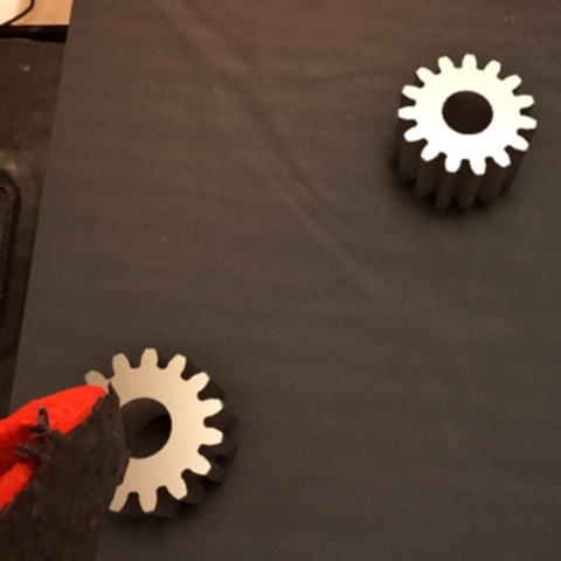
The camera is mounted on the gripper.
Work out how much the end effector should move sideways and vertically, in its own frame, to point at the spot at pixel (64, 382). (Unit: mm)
101 millimeters to the left / 61 millimeters down
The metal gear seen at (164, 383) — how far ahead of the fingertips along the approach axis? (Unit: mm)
about 88 millimeters
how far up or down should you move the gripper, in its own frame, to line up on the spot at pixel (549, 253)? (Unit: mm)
32 millimeters down
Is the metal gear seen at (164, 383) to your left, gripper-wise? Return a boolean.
true
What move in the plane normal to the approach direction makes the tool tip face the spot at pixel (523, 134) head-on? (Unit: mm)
36 millimeters to the right / 5 millimeters up
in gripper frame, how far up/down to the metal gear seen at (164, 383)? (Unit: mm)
49 millimeters down
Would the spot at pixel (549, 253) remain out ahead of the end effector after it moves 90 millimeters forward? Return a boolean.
true
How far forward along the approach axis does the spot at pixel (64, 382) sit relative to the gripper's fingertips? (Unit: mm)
about 110 millimeters
